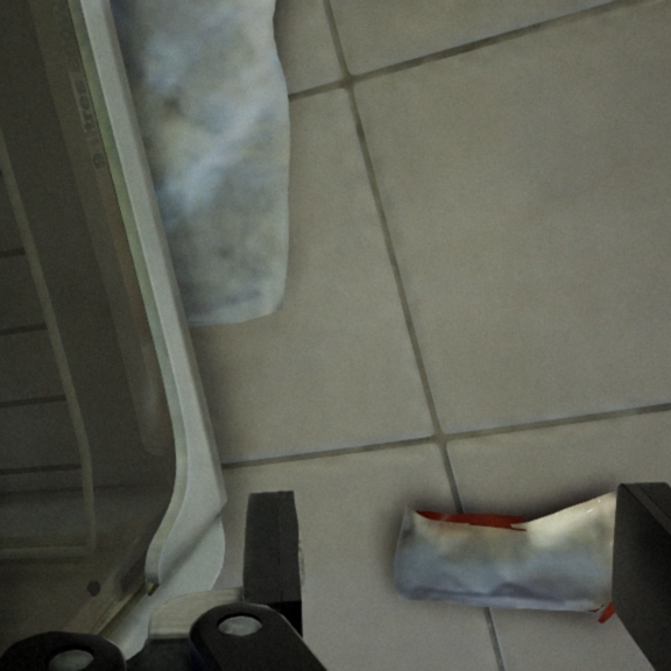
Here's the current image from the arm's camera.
To grab the sauce packet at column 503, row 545, do I steer left or right? Right.
Tell me whether the surface at column 273, row 108 or the surface at column 548, row 295 is closer to the end effector's fingertips. The surface at column 548, row 295.
I need to line up with the surface at column 245, row 361. How far sideways? Left by 32 mm.
How far forward must the end effector still travel before its fingertips draw even with the sauce packet? 142 mm.
